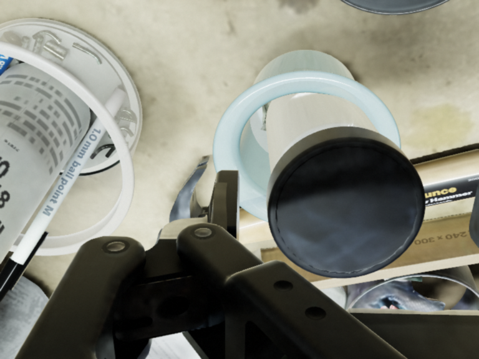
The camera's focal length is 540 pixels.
> how far left or right do the fingers have to go to be in line with the white ballpoint pen at (90, 144)
left 11.5 cm
> Before approaching the surface at (240, 68), how far must I move horizontally and vertically to be lined up?
left 3.7 cm, then up 1.1 cm
> Where do I need to move, side to side and up and down, to be pointing at the surface at (183, 13)?
left 6.6 cm, then up 3.9 cm
> What vertical offset, in the gripper frame, lies between the surface at (333, 280) and the gripper's approach axis?
down 10.7 cm
> What is the remaining forward travel for the fingers to reach the surface at (333, 280)?
10.3 cm
